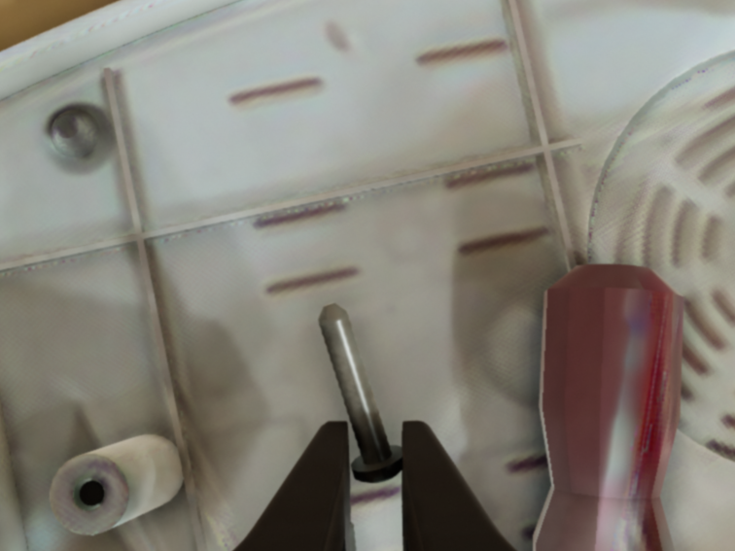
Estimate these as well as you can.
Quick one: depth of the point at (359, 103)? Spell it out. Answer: Fifteen centimetres
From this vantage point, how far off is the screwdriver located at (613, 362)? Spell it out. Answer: Thirteen centimetres
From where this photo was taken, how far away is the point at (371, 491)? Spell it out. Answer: Fifteen centimetres
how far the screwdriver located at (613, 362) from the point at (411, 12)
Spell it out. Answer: Seven centimetres
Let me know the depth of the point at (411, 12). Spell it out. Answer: Sixteen centimetres
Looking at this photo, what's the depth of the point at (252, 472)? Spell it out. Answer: Fifteen centimetres
